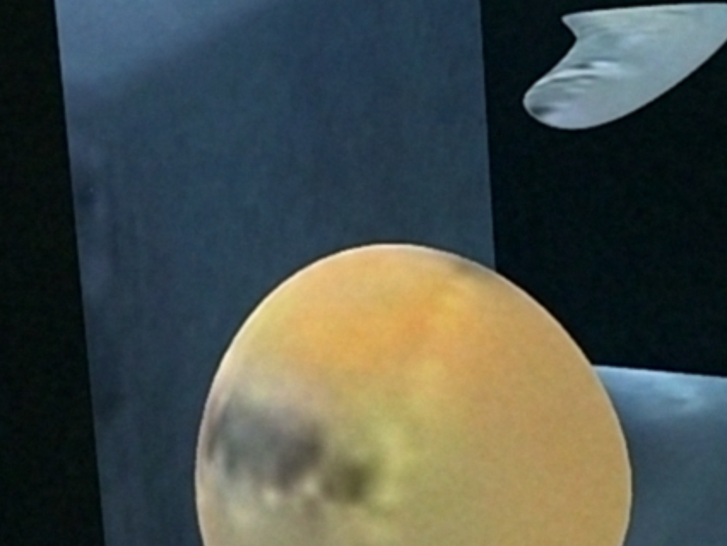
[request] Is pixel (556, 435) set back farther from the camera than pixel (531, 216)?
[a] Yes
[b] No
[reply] b
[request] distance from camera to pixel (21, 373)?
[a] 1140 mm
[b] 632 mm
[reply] b
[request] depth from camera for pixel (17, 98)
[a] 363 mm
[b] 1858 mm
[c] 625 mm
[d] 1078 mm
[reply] c
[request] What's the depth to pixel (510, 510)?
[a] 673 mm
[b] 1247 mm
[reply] a
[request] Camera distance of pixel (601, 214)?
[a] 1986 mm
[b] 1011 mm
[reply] b
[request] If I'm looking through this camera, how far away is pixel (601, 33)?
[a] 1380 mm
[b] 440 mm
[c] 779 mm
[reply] c
